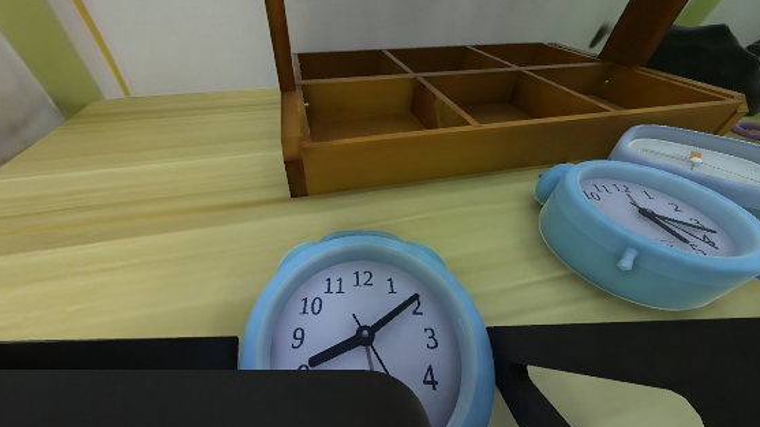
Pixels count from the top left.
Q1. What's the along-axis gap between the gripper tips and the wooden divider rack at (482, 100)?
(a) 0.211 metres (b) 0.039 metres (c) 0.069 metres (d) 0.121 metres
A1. a

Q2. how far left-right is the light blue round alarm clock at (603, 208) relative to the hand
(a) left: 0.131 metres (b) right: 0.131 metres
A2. b

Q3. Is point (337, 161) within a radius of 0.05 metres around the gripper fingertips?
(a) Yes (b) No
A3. b

